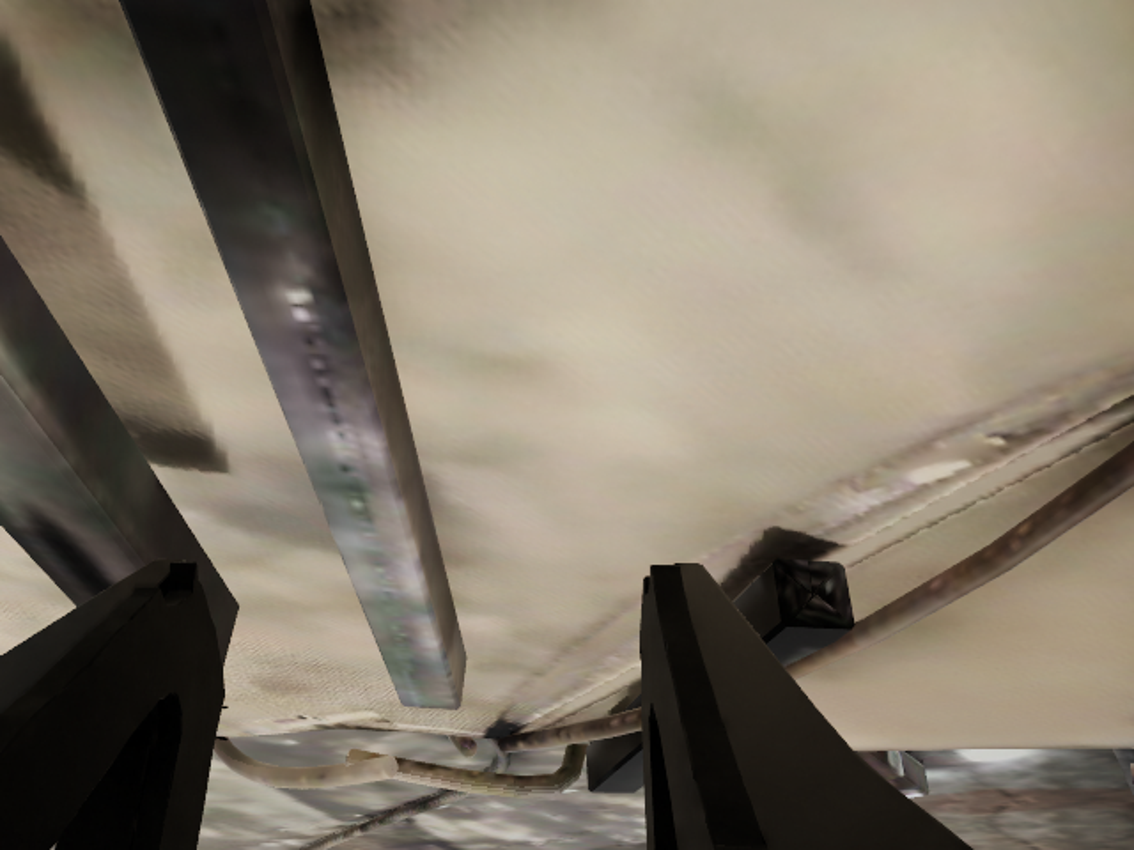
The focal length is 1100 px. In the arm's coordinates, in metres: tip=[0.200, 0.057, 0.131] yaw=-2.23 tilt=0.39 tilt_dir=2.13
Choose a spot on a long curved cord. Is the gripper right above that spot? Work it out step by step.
Long curved cord: pixel (520, 785)
Spot straight below the gripper: (535, 145)
Error right in the picture: about -0.009 m
Error up in the picture: about -0.241 m
Picture right, in the arm's axes = (cos(yaw), sin(yaw)) = (cos(-2.23), sin(-2.23)) = (-0.612, -0.790)
Picture up, in the arm's axes = (-sin(yaw), cos(yaw)) = (0.790, -0.612)
Move = error right * picture right + error up * picture up = -0.009 * (-0.612, -0.790) + (-0.241) * (0.790, -0.612) = (-0.185, 0.155) m
New position = tip + move = (0.200, 0.057) + (-0.185, 0.155) = (0.015, 0.212) m
Length of the move = sqrt((-0.185)^2 + 0.155^2) = 0.241 m
Lined up (within 0.02 m)? 0.241 >= 0.02, so no
